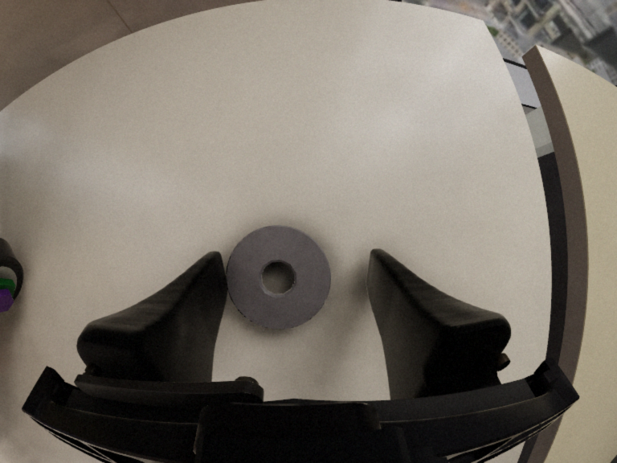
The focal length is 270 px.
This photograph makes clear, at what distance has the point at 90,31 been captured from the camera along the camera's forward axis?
1.285 ft

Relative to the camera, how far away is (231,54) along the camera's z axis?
13.1 cm

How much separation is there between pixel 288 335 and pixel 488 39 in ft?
0.84

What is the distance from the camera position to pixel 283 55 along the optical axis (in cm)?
13.2

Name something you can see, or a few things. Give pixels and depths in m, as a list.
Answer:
- gray round disc [306,257]: 0.116 m

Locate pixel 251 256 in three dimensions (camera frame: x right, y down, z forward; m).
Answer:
(-0.025, 0.011, 0.115)

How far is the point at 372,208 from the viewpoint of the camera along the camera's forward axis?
0.13 metres

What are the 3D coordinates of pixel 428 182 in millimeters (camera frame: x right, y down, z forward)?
(64, -26, 131)

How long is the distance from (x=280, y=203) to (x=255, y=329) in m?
0.06

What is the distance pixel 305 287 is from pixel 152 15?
754 millimetres

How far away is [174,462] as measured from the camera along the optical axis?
0.99 inches

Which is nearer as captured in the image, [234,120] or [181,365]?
[181,365]

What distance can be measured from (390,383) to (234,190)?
10.9cm

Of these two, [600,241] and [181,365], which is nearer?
[181,365]

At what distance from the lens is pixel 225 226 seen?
0.415ft

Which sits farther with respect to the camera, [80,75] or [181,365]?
[80,75]

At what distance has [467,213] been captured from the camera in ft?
0.43

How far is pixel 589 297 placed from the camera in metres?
0.13
